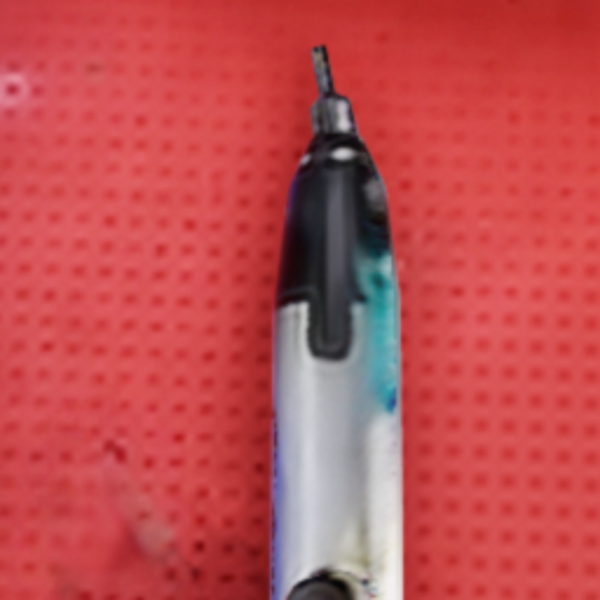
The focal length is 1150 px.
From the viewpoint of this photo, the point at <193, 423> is 0.165 m away.
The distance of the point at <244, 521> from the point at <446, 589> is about 0.030 m.
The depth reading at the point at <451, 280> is 0.175 m.
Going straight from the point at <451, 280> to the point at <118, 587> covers 0.067 m.
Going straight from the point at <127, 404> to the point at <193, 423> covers 0.010 m.
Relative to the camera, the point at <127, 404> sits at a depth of 0.165 m.
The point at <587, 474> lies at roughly 0.171 m from the camera.
